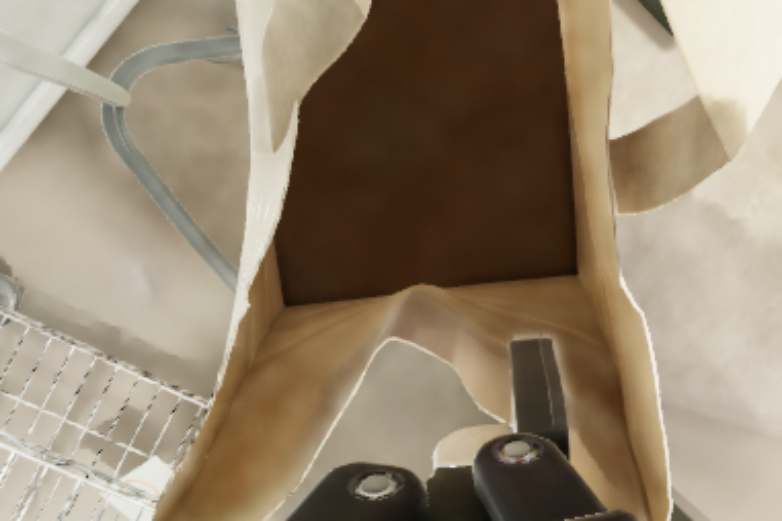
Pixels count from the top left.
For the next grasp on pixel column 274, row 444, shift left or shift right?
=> Left
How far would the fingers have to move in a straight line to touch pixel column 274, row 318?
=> Roughly 37.6cm
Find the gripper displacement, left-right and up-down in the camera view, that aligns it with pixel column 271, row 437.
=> Left by 9.2cm, down by 6.0cm
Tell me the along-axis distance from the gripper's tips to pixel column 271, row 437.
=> Roughly 8.9cm
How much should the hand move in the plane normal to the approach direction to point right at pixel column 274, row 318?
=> Left by 14.2cm, down by 12.0cm
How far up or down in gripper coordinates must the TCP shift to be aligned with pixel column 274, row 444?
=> Down by 5.8cm
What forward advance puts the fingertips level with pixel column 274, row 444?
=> Roughly 8.2cm
